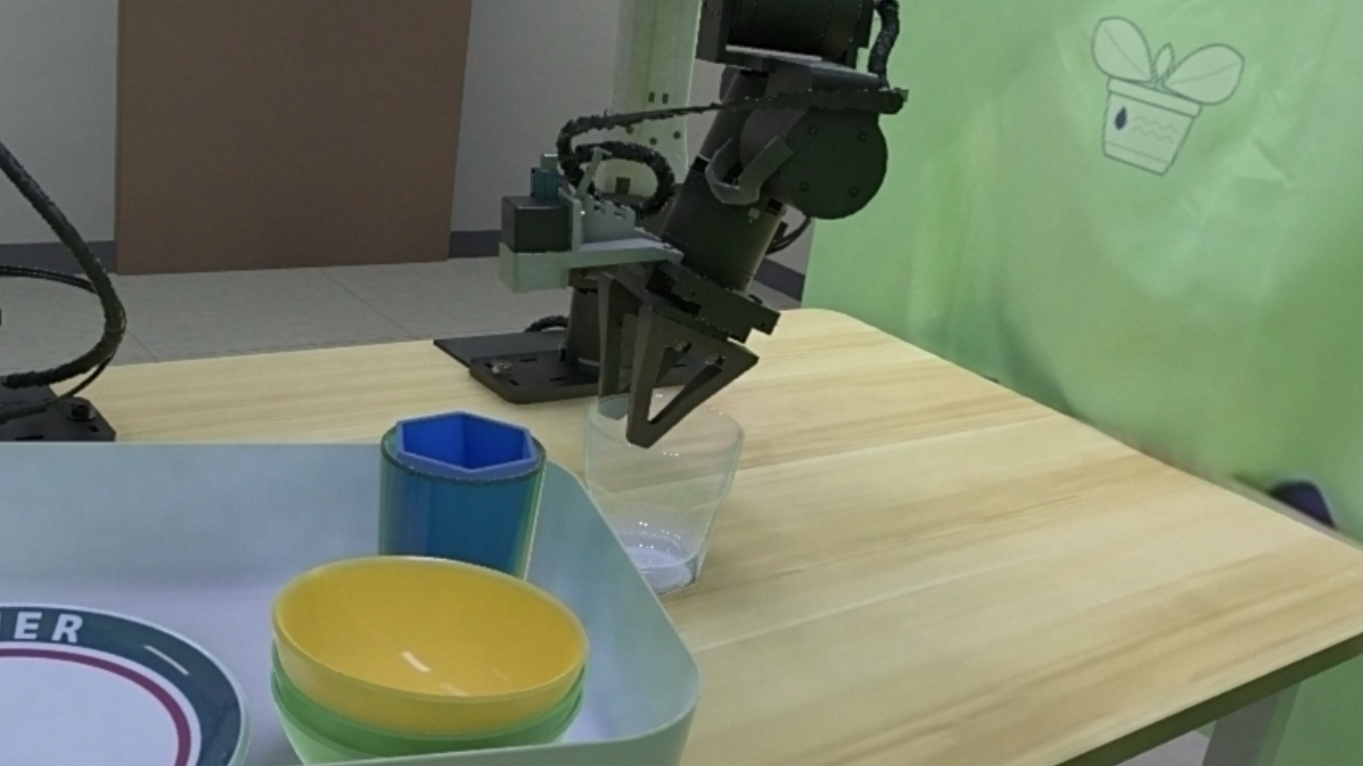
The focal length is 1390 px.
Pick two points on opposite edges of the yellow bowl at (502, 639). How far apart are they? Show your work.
Real size ≈ 11.6 cm
Opposite edges: (273, 631), (585, 659)
Apparent size = √((585 − 273)² + (659 − 631)²) = 313 px
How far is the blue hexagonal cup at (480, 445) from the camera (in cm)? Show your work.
Real size ≈ 6.1 cm
Opposite edges: (396, 445), (533, 445)
Apparent size = 533 − 396 = 137 px
Distance = focal length × real size / apparent size = 1390 × 6.1 / 137 = 61.9 cm
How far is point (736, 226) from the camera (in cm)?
73.5
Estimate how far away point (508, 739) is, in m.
0.49
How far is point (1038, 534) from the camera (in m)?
0.90
